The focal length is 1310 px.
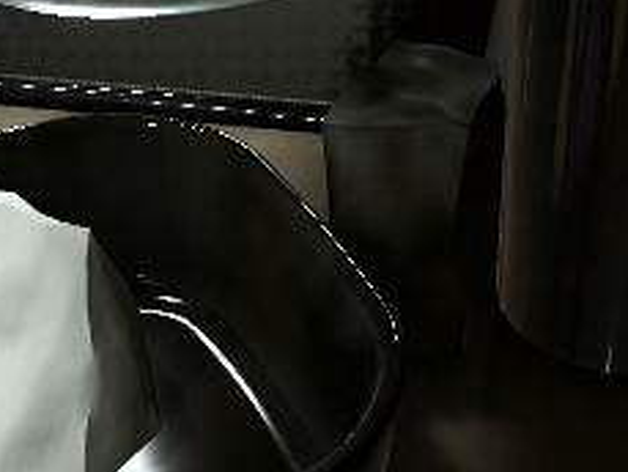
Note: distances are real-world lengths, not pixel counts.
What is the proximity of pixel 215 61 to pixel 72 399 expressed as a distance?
0.598 feet

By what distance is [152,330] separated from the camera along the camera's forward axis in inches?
12.35

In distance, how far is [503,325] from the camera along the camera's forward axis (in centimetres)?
31.9

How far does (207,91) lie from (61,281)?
6.08 inches

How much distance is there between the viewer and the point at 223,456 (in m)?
0.28

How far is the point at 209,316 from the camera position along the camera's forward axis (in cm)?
31.6

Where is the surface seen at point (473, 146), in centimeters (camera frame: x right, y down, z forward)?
(3.5, -1.9, 28.6)

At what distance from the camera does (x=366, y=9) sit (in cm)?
45.4

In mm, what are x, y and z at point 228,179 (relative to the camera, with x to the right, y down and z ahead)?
(-19, -13, 303)

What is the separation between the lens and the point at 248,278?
307 mm

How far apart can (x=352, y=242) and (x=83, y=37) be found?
0.19 m

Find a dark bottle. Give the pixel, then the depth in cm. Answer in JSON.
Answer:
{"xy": [604, 275], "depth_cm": 28.7}

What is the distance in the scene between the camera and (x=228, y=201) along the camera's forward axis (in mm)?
306

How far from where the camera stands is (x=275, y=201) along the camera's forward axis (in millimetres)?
286
